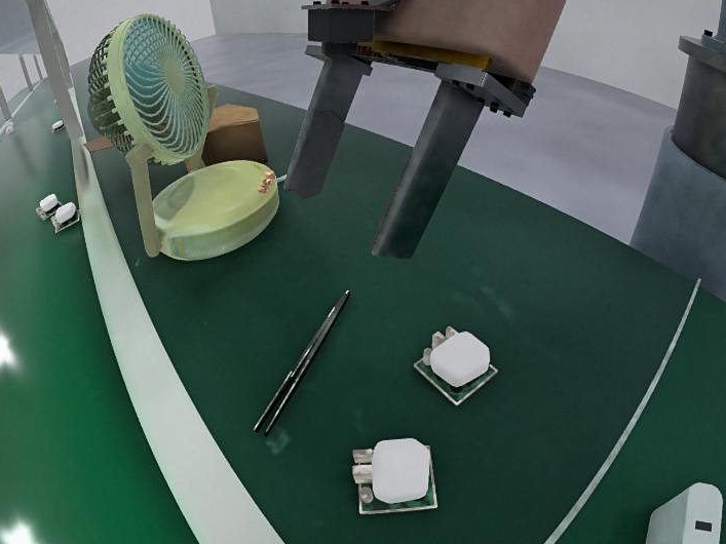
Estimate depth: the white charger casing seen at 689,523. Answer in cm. 11.9
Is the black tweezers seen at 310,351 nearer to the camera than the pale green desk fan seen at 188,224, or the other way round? black tweezers
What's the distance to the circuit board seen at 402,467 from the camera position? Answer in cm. 18.8
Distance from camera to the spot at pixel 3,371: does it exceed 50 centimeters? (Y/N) N
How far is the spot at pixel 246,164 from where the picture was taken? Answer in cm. 42.3
